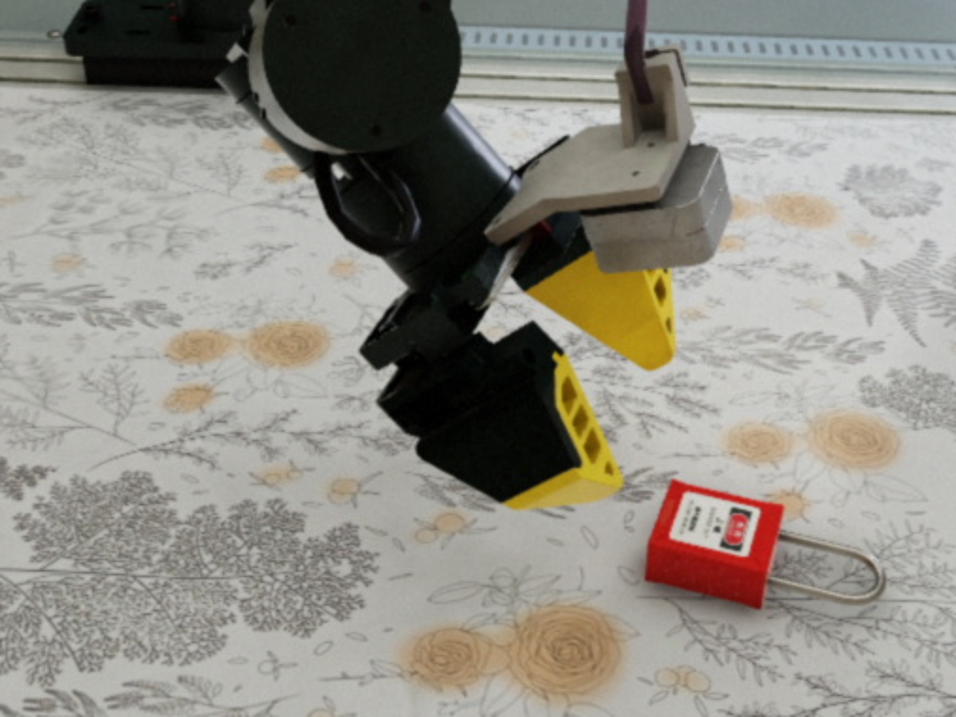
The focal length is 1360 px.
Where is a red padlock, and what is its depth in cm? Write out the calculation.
Position in the image: (713, 536)
Edges: (654, 528), (886, 586)
Size in the image = sqrt((886 - 654)**2 + (586 - 528)**2) = 239 px
Real size ~ 8.8 cm
Depth = focal length * real size / size in the image = 1360 * 8.8 / 239 = 50.1 cm
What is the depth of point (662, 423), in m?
0.598
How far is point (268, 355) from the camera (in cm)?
62.9
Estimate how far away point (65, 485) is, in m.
0.551
